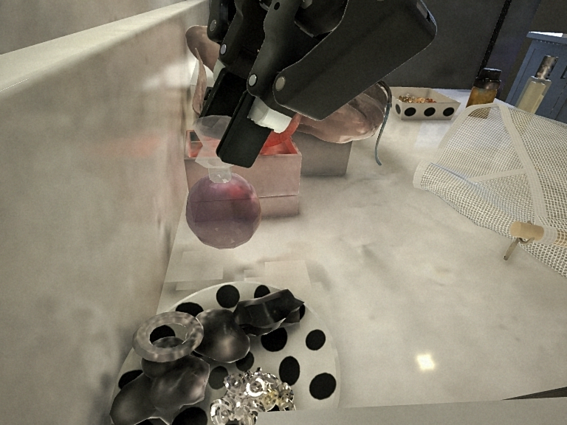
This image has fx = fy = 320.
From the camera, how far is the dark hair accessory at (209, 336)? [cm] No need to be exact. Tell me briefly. Estimated at 15 cm.
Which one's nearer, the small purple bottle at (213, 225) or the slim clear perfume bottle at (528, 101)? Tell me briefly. The small purple bottle.
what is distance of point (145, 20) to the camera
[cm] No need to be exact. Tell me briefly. Approximately 22 cm.
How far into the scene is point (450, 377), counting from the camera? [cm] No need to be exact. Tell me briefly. About 18 cm.
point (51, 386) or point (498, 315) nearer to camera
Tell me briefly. Point (51, 386).
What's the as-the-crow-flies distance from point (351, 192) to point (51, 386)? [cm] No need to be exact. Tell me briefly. ~30 cm
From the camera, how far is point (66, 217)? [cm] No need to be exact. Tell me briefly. Somewhere near 10 cm.
